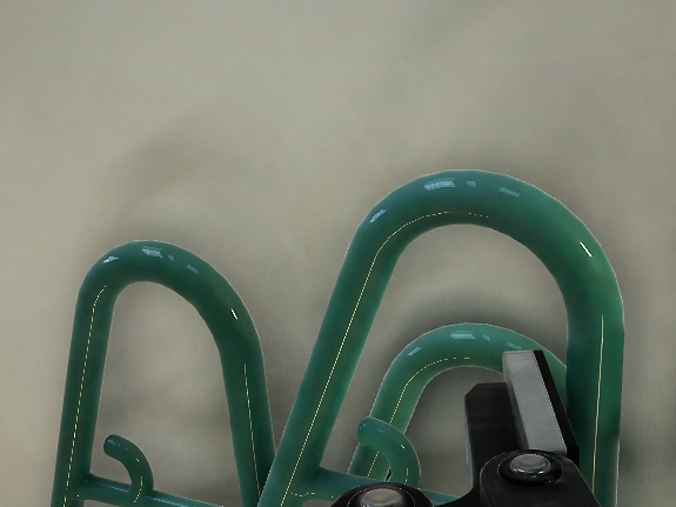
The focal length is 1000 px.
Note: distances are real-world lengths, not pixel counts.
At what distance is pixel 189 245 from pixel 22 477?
0.319 ft

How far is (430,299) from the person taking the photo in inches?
7.85

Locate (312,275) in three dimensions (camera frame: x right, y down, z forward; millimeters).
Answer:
(-5, 5, 212)

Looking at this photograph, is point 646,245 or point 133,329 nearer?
point 646,245

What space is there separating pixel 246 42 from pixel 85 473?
10.9 cm

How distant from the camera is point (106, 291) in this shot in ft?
0.69

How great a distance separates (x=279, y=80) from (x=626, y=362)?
0.285 ft

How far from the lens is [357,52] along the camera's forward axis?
190 mm

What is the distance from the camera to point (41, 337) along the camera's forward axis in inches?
10.15

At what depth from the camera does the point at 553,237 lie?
14.5 cm

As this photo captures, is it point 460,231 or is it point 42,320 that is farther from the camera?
point 42,320

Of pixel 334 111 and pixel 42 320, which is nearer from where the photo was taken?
pixel 334 111

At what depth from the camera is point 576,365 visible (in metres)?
0.15

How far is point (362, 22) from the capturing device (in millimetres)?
188

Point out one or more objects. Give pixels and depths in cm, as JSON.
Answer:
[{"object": "green hanger", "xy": [590, 382], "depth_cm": 15.0}]

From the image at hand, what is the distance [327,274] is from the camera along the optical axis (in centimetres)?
21.0

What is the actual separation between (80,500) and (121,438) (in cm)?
2.3

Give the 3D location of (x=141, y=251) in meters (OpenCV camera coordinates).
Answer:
(-0.039, 0.000, 0.203)
